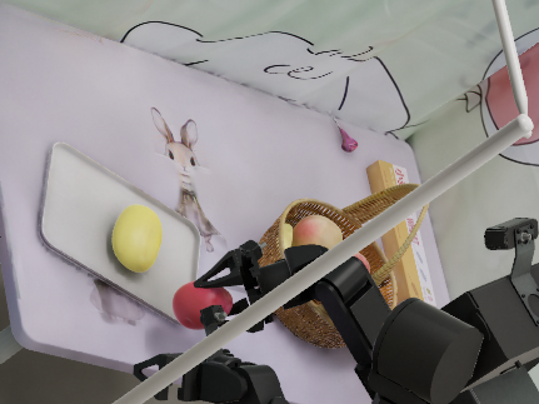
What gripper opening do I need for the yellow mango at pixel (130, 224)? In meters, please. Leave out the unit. 0.08
